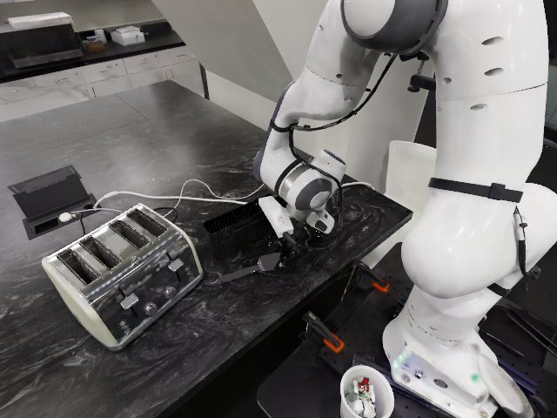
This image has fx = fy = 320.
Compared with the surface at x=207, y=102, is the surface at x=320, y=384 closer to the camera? Yes.
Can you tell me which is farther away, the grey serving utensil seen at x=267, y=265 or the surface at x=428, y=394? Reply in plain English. Comparing how far the grey serving utensil seen at x=267, y=265 and the surface at x=428, y=394 are from the camera, the farther is the grey serving utensil seen at x=267, y=265.
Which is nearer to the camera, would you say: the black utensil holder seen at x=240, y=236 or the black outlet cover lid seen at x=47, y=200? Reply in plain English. In the comparison between the black utensil holder seen at x=240, y=236 and the black outlet cover lid seen at x=47, y=200, the closer to the camera is the black utensil holder.
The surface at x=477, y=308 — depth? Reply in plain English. The estimated depth of the surface at x=477, y=308 from the camera is 18.6 inches.
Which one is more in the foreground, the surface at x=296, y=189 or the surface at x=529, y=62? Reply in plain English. Between the surface at x=296, y=189 and the surface at x=529, y=62, the one closer to the camera is the surface at x=529, y=62.
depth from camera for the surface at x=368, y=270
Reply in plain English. From where the picture was taken, the surface at x=368, y=270 is about 32.1 inches away.
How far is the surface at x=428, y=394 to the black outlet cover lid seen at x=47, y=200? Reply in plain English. The distance from the surface at x=428, y=394 to the black outlet cover lid seen at x=47, y=200 is 49.1 inches.
